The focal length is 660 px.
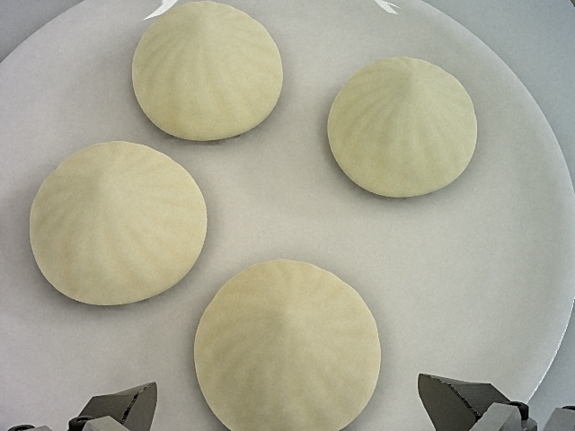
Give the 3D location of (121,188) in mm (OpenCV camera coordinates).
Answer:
(-73, -12, 291)

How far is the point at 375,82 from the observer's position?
0.329 meters

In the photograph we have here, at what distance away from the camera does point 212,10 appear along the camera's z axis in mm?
345

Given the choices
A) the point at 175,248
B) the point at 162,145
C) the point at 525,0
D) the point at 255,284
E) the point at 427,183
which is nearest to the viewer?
the point at 255,284

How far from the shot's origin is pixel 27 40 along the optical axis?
14.35 inches

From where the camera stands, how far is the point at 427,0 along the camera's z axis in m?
0.429

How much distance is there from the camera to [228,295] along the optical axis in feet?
0.928

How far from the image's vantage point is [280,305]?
0.869ft

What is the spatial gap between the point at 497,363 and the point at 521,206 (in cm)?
8.7

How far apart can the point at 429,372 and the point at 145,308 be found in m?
0.136

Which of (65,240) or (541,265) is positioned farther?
(541,265)

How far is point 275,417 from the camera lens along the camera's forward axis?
0.262 meters

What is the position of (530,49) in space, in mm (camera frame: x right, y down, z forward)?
(151, -103, 411)

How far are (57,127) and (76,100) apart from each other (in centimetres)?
2.0

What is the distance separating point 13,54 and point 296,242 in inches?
7.33

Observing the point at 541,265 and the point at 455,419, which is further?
the point at 541,265

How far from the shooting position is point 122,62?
0.383 metres

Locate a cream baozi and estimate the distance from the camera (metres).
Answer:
(260, 349), 0.261 metres
